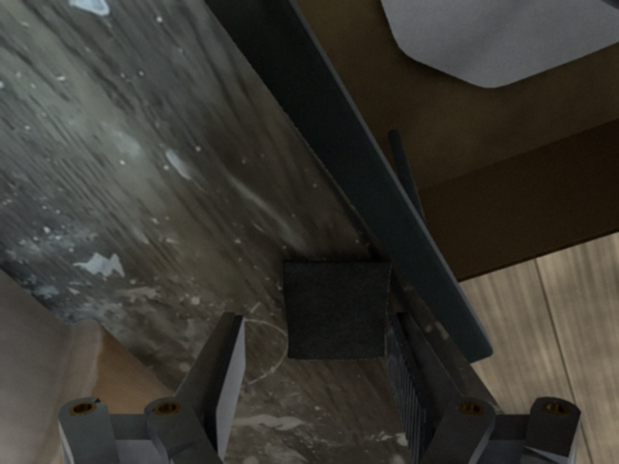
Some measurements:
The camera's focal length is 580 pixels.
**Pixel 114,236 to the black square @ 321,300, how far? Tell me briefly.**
8 cm

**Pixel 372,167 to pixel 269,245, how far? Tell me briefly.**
6 cm

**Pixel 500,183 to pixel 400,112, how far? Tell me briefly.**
20 cm

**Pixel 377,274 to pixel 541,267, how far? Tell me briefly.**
65 cm

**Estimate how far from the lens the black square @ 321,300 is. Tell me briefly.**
Looks like 21 cm.

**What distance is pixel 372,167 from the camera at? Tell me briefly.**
Estimated at 23 cm.

